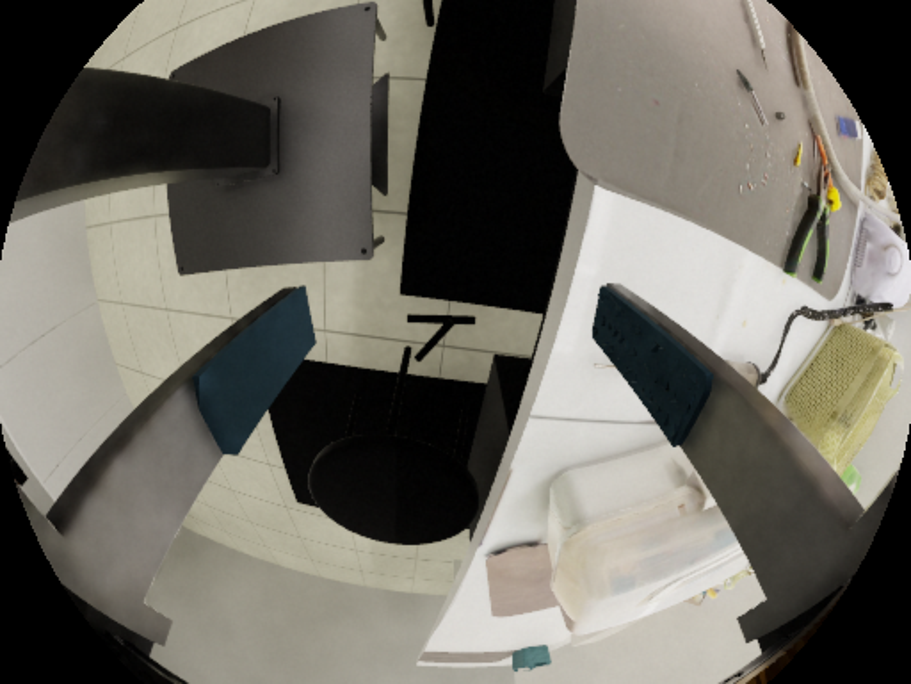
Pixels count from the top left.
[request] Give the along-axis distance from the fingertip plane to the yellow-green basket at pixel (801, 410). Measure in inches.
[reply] Looks like 1.6in.
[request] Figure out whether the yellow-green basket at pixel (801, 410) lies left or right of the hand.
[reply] The yellow-green basket at pixel (801, 410)? right.
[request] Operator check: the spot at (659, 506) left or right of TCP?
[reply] Easy: right.
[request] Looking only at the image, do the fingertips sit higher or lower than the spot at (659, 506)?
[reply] The fingertips are higher in the image.
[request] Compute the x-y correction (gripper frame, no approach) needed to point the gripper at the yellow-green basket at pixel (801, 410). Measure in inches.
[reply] Go 14.5in to the right and 4.5in down.
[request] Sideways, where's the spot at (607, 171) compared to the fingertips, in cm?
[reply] Looks like 8.4cm to the right.
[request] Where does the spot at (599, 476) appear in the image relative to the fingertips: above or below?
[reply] In the image, the spot at (599, 476) is below the fingertips.
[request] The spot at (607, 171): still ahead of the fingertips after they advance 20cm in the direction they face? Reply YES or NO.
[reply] NO.
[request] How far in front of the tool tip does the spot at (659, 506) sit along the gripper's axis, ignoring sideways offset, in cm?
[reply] Looks like 1.4cm.
